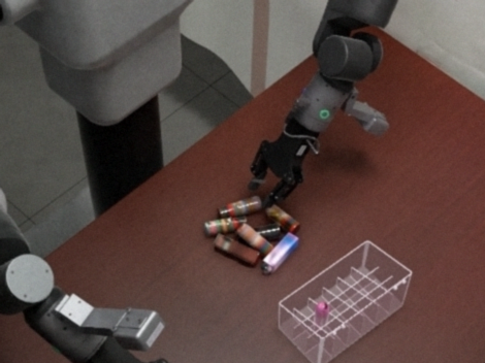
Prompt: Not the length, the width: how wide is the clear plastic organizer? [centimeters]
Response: 11

